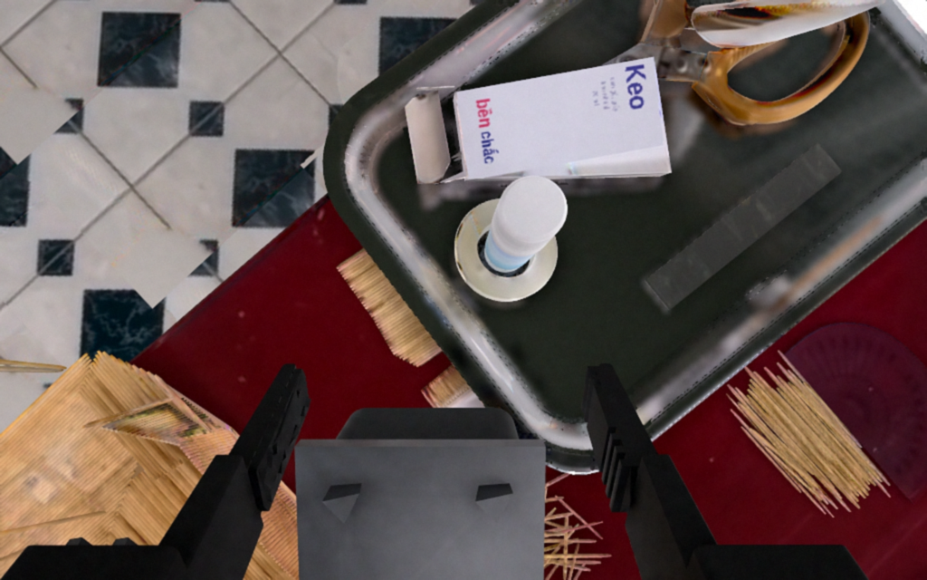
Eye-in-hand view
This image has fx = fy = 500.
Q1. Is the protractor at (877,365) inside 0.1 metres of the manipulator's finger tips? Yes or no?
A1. no

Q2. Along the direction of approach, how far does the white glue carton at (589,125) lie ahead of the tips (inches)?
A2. 5.1

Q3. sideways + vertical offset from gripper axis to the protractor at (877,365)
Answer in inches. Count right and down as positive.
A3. [+8.3, +2.3]

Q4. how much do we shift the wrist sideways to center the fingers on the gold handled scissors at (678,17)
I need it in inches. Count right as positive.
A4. +4.4

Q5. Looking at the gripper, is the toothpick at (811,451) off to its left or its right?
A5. right

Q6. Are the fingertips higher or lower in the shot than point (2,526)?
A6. higher

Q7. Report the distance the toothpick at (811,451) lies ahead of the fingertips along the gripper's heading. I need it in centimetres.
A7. 5.9

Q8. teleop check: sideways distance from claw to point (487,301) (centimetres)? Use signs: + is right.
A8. +1.7

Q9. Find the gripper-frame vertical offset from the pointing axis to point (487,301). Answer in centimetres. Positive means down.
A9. +2.9

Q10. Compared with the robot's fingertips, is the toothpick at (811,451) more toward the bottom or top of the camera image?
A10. bottom

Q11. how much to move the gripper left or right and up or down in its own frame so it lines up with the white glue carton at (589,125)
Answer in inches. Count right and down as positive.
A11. [+2.6, -1.9]

